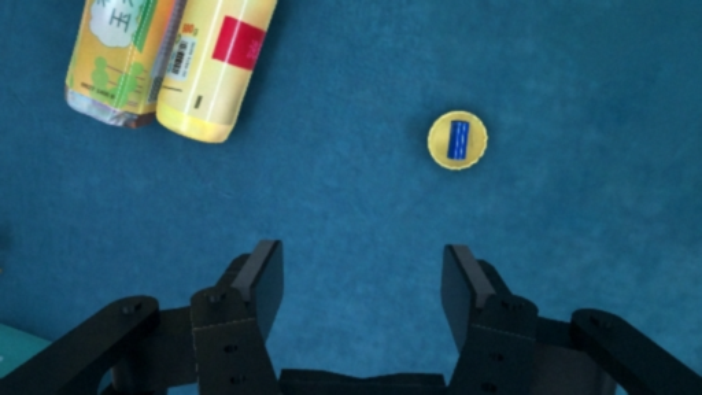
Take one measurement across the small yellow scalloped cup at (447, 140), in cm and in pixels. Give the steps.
Actual size ≈ 4.7 cm
Edges: (427, 140), (486, 140)
Apparent size = 486 − 427 = 59 px
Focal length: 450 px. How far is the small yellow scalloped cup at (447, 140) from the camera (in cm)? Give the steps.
Distance from the camera = focal length × actual size / apparent size = 450 × 4.7 / 59 = 35.8 cm
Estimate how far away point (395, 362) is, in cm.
44.5
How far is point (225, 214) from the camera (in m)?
0.41
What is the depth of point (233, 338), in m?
0.09
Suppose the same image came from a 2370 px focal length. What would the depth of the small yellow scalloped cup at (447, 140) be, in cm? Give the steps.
Distance from the camera = focal length × actual size / apparent size = 2370 × 4.7 / 59 = 188.8 cm
